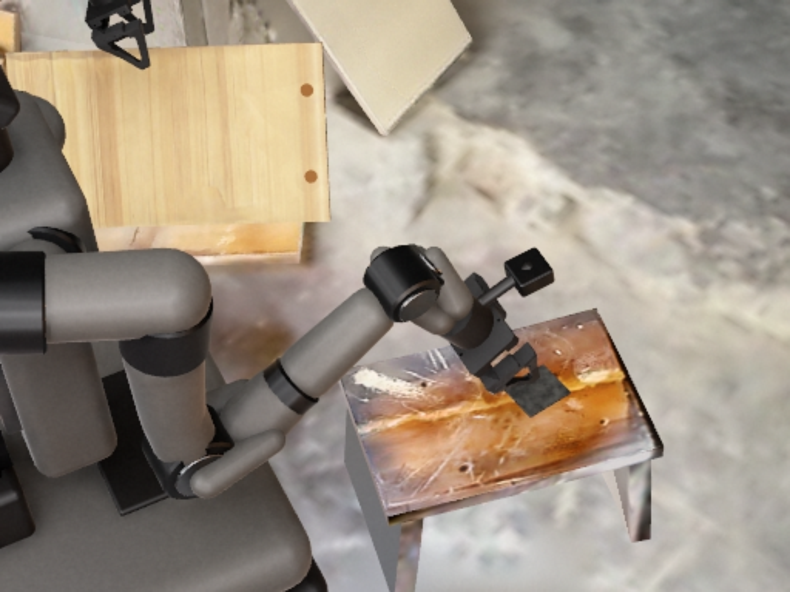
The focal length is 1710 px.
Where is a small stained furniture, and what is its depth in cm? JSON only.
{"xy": [417, 418], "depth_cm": 202.0}
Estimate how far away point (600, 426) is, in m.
2.003
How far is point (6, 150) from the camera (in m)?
1.609
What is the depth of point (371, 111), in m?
2.498
